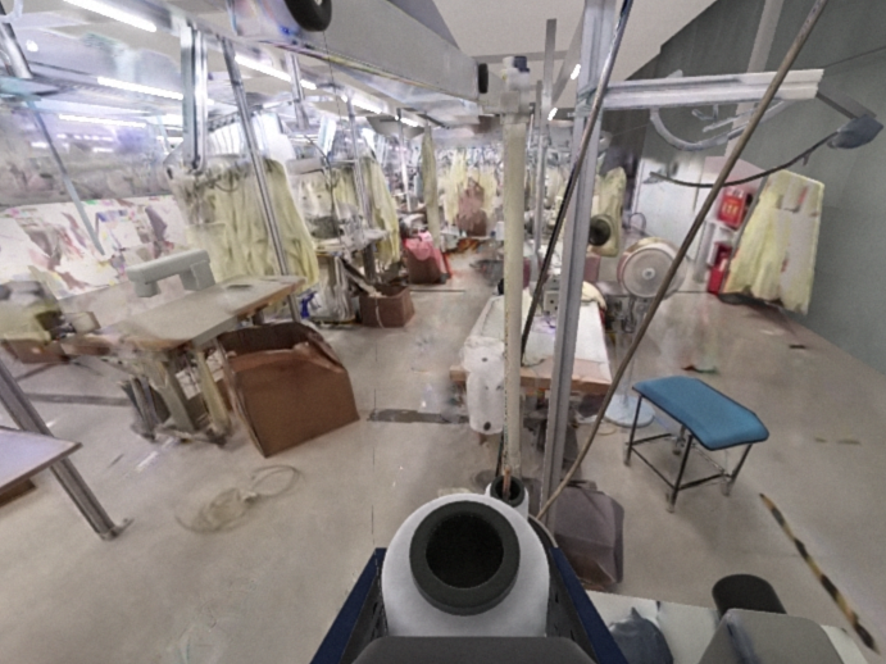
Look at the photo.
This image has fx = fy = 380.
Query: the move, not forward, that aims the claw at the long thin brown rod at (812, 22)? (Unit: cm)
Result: right by 21.0 centimetres, up by 28.1 centimetres
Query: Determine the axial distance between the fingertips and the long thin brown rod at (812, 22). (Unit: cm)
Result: about 11.1 centimetres
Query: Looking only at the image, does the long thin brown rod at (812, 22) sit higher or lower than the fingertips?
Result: higher
